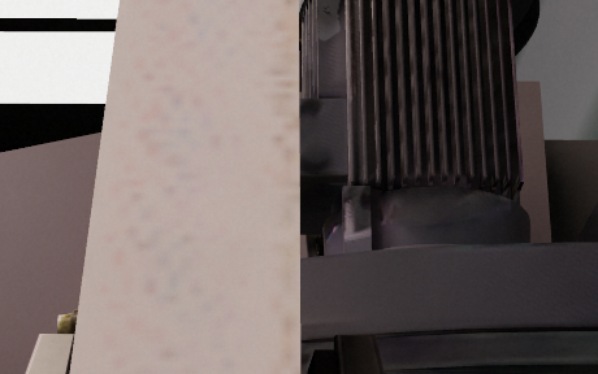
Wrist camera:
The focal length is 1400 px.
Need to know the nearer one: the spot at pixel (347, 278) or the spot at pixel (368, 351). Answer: The spot at pixel (368, 351).
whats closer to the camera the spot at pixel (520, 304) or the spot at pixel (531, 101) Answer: The spot at pixel (520, 304).
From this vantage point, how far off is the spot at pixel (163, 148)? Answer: Approx. 5 inches.
